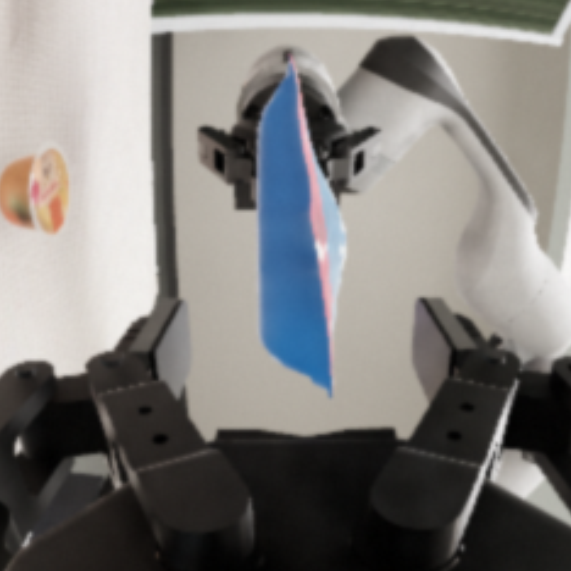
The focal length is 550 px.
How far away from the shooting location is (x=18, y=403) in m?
0.10

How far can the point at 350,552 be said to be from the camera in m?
0.06

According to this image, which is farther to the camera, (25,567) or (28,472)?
(28,472)

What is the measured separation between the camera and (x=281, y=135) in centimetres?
16.8

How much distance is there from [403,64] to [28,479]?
1.555ft

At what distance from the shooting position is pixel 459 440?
0.250 ft

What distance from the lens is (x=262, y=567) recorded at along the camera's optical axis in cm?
6.2

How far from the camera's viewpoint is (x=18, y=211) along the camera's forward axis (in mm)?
420

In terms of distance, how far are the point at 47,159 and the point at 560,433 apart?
442mm

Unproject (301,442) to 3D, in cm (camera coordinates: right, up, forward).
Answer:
(0.2, -2.6, 8.7)

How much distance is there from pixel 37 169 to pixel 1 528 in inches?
15.75

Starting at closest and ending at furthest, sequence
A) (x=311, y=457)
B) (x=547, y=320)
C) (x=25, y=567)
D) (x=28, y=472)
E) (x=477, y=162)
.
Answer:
(x=25, y=567) < (x=311, y=457) < (x=28, y=472) < (x=477, y=162) < (x=547, y=320)

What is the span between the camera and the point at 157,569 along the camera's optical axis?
61 mm

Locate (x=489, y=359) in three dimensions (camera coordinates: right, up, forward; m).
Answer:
(0.043, -0.016, 0.109)

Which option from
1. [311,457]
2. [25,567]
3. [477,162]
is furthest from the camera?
[477,162]

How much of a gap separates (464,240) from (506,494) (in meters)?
0.55

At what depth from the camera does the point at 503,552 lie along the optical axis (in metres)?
0.06

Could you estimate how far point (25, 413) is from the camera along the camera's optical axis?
0.10 m

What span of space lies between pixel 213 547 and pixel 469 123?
52.2cm

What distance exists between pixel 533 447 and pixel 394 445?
44mm

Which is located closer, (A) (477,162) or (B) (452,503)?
(B) (452,503)

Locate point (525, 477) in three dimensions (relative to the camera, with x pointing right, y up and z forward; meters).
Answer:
(0.303, -0.245, 0.619)
